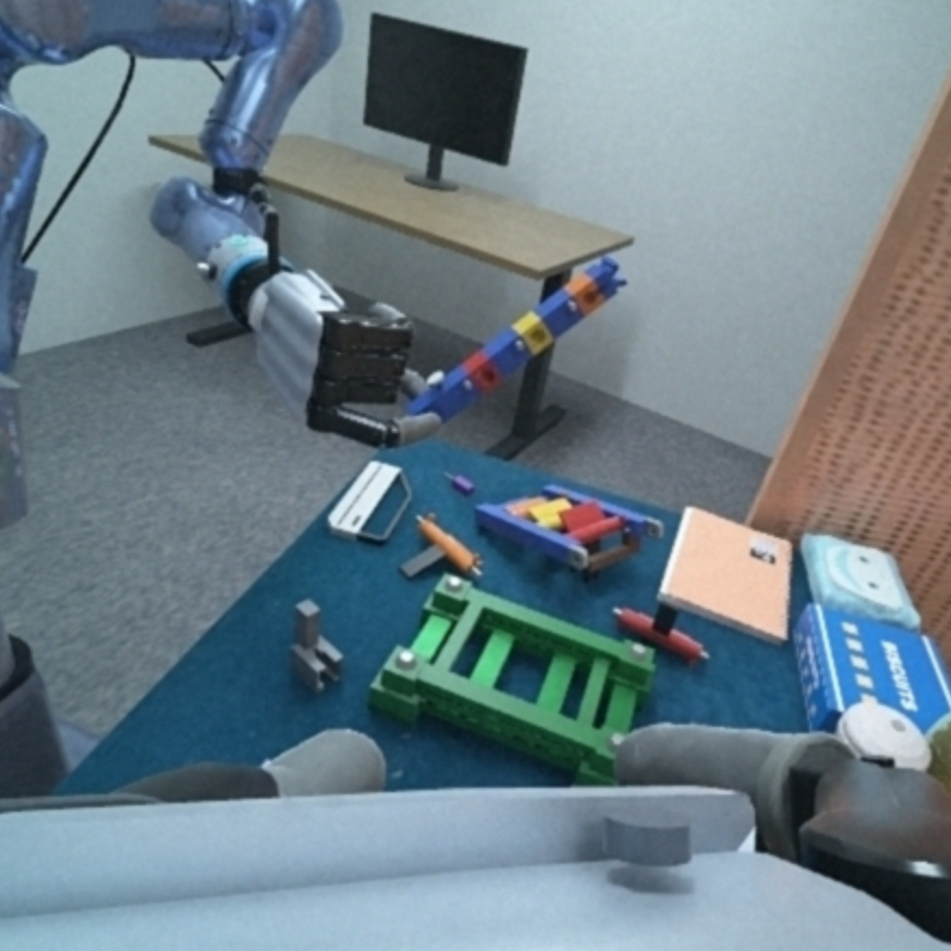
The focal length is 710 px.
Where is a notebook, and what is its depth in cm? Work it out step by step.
Location: (745, 593)
Endpoints: (671, 552), (789, 595)
Size in the image = sqrt((789 - 671)**2 + (595 - 552)**2) = 126 px
True size ~ 14.8 cm
Depth = focal length * true size / size in the image = 710 * 14.8 / 126 = 83.4 cm
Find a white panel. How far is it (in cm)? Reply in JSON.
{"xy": [355, 505], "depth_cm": 85.6}
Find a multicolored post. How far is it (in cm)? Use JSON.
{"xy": [455, 397], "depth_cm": 50.7}
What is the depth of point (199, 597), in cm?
166.7
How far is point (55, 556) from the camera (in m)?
1.69
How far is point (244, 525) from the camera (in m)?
1.91
